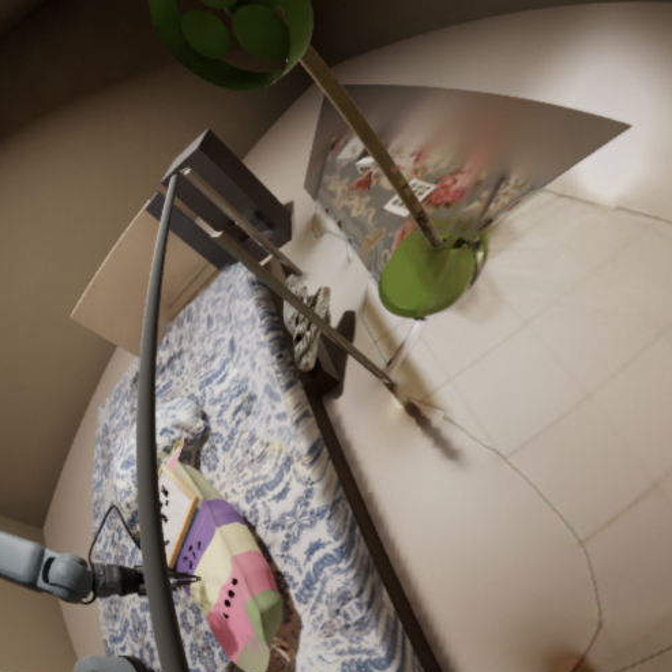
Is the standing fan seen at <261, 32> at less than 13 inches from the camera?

no

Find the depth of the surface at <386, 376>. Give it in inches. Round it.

43 inches

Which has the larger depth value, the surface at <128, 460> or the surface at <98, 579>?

the surface at <128, 460>

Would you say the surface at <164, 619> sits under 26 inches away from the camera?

yes

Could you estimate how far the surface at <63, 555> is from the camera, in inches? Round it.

21 inches

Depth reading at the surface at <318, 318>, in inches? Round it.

34 inches

